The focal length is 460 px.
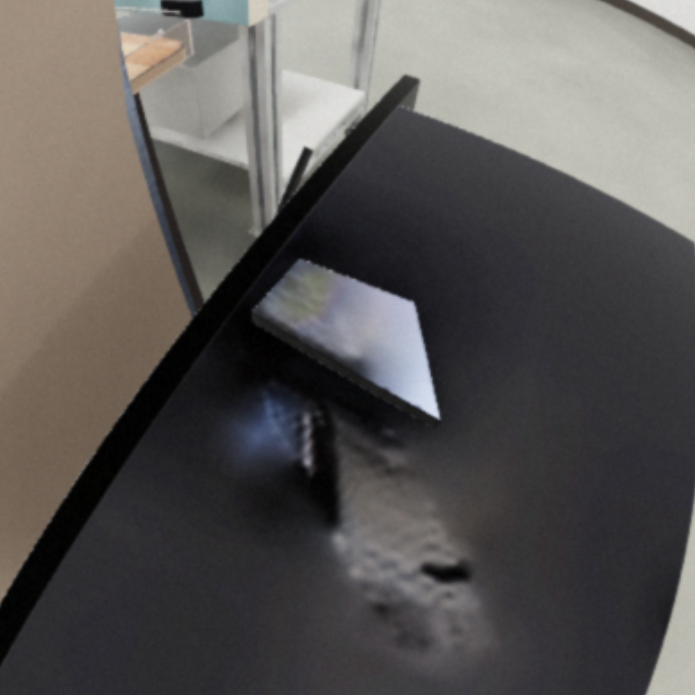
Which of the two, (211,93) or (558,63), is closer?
(211,93)

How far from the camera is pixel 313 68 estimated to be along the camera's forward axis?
4.019ft

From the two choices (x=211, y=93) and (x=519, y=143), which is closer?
(x=211, y=93)

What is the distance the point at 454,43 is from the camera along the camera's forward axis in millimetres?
1421

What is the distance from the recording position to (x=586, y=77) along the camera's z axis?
143.4 cm

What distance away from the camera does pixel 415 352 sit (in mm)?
156

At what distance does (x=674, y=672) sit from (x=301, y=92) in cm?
131.4

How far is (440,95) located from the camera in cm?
120.3

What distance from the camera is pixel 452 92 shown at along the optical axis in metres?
1.22

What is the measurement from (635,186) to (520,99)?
46.4cm

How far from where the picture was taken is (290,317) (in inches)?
6.23

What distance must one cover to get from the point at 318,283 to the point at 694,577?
89.9 cm

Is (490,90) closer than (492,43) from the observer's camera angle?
Yes

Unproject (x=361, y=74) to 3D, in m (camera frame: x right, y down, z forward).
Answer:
(0.030, -0.547, 0.809)

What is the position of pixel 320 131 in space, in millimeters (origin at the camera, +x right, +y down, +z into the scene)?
(-48, -388, 762)

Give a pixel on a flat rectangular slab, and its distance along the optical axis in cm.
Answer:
(306, 311), 16.0 cm

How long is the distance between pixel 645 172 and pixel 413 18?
3.614 ft

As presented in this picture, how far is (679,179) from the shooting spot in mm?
1162
